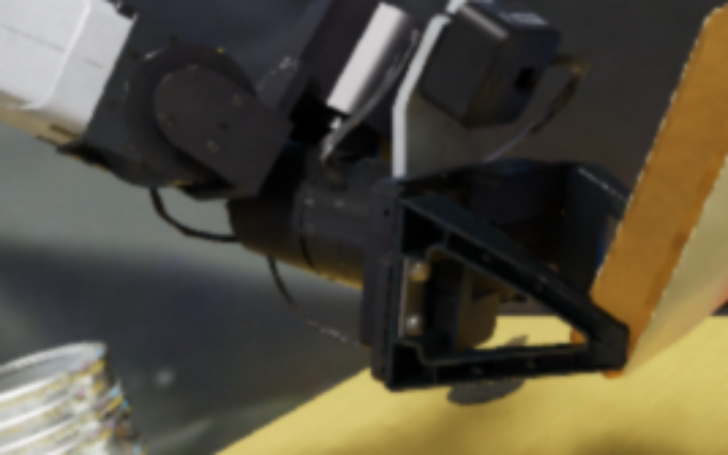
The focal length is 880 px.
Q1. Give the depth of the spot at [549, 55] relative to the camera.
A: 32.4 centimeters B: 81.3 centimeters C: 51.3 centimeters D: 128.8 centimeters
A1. A

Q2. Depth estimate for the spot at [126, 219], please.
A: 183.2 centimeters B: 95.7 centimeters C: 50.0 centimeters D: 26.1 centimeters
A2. B

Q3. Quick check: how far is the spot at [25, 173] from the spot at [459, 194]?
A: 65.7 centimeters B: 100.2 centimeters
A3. A

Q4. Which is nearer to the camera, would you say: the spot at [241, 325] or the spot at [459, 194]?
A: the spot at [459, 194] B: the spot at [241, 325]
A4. A

